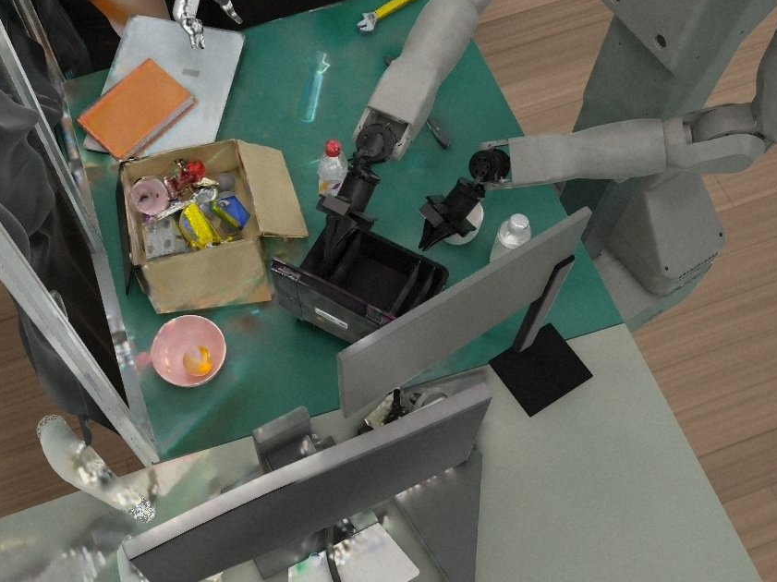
**Question:** What is the longest measurement of the orange book @ (159,99)?
A. 0.4 feet
B. 0.2 feet
C. 1.7 feet
D. 0.8 feet
**Answer:** D

**Question:** Who's farther from the camera here, the computer monitor @ (301,479) or the yellow adjustable wrench @ (373,18)?
A. the computer monitor
B. the yellow adjustable wrench
**Answer:** B

**Question:** If I drew a straight line from the computer monitor @ (301,479) to the pink cup @ (151,204), how long would it be?
A. 6.0 feet
B. 2.7 feet
**Answer:** B

**Question:** Edge to edge, how wide is the pink cup @ (151,204)?
A. 0.4 feet
B. 0.2 feet
C. 0.1 feet
D. 0.3 feet
**Answer:** D

